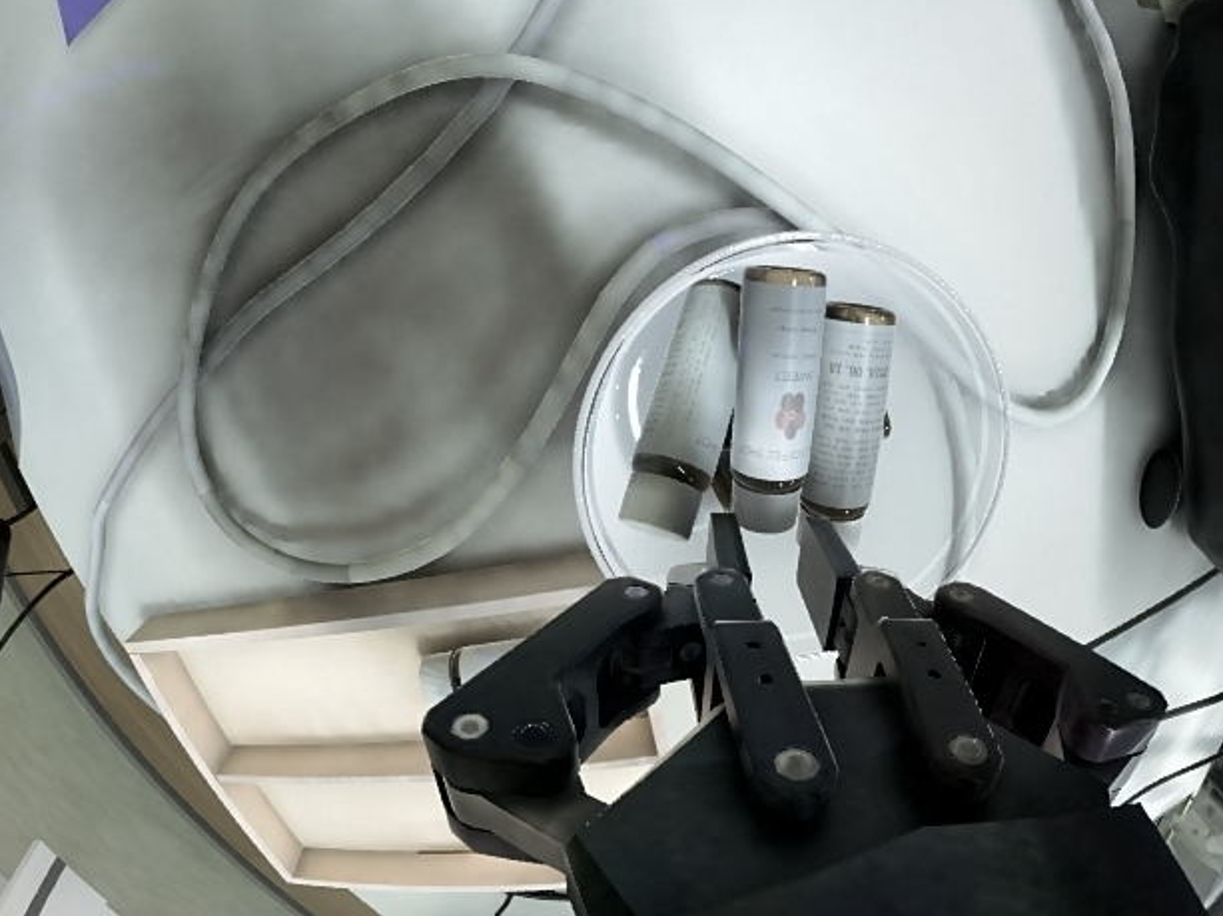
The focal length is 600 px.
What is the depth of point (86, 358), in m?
0.176
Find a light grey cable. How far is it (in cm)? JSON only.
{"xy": [372, 222], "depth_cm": 16.6}
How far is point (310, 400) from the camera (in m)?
0.196
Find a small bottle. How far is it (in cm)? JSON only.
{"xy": [779, 310], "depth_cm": 14.9}
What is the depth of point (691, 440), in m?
0.161
